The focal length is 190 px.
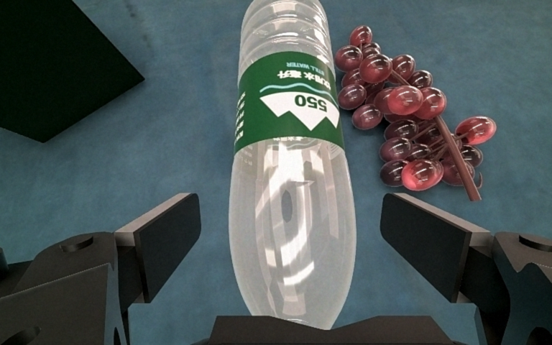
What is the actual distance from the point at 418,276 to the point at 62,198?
25.1 cm

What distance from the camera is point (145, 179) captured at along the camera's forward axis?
5.49 inches

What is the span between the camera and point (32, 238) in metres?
0.126

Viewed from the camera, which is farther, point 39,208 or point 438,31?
point 438,31

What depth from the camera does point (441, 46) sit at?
183 millimetres

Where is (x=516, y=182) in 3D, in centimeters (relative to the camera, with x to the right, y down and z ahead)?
(17.9, 0.7, 13.8)

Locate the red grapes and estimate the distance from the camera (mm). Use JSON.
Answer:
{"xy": [431, 136], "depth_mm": 134}

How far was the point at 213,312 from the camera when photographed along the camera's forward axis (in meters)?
0.112

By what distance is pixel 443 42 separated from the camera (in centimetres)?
18.5

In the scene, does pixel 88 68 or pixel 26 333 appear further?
pixel 88 68

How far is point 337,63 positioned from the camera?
15.3 centimetres

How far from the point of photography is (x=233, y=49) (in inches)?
7.18

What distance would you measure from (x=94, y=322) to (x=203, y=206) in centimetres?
11.9

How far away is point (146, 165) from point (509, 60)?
1.114 feet

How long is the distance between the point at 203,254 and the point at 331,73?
137mm

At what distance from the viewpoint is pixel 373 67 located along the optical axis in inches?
5.16

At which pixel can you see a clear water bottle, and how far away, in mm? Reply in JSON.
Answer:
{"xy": [276, 142], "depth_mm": 79}

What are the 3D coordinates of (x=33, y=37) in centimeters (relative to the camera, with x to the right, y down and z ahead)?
(-14.7, -8.2, 11.2)

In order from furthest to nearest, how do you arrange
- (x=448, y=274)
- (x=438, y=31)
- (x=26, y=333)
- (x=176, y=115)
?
1. (x=438, y=31)
2. (x=176, y=115)
3. (x=448, y=274)
4. (x=26, y=333)
